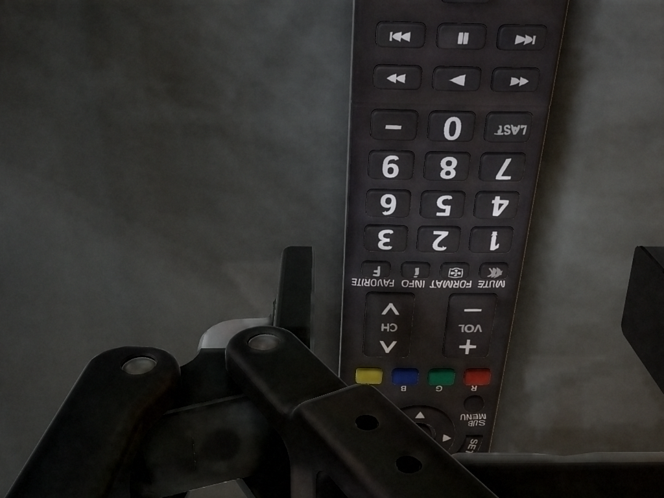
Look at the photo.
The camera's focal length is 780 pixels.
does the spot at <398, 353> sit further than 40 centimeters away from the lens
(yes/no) no
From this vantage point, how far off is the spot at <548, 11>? It's 17.8 centimeters away.
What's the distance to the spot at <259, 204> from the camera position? I'd estimate 22.8 centimeters.
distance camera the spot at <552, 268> About 24.1 centimeters.
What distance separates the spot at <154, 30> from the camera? Close to 20.3 centimeters.
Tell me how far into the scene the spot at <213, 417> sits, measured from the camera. That's 11.8 centimeters.
